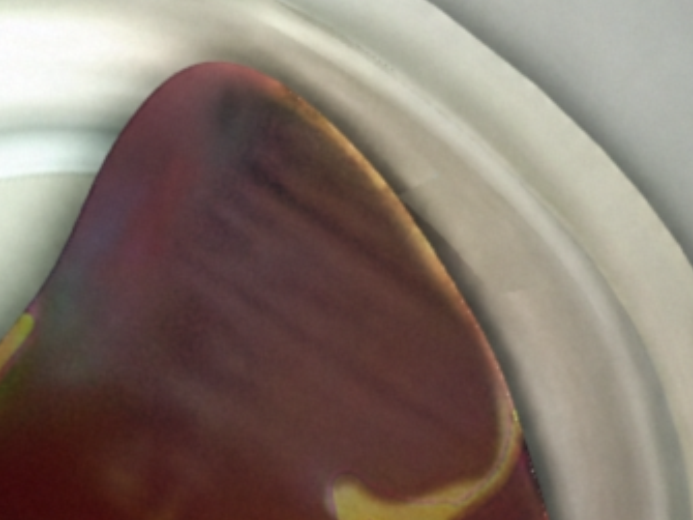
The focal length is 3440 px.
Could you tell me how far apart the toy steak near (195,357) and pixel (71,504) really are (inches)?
0.9 inches
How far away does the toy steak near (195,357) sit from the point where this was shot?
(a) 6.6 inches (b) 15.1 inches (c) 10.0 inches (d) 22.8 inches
b
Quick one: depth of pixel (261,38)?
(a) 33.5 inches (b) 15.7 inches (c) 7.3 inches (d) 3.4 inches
b
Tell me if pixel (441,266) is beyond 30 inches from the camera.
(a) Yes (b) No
b
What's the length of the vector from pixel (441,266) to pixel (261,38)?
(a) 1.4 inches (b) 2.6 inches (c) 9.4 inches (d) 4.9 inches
a
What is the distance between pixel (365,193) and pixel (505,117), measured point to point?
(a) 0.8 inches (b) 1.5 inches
a
